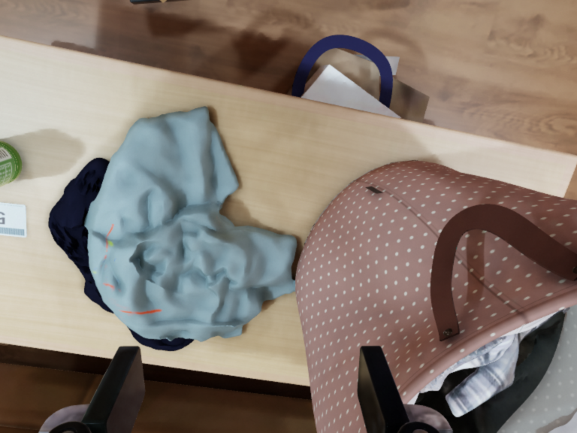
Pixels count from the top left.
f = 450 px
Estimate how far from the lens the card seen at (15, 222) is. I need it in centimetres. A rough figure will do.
69 centimetres.
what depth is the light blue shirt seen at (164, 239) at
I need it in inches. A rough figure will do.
24 inches.
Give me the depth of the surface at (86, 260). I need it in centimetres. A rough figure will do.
70 centimetres.
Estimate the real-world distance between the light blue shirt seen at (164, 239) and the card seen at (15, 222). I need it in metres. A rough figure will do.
0.27 metres.
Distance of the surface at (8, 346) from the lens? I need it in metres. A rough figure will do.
1.24 metres.
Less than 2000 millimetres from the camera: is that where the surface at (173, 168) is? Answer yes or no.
Yes.
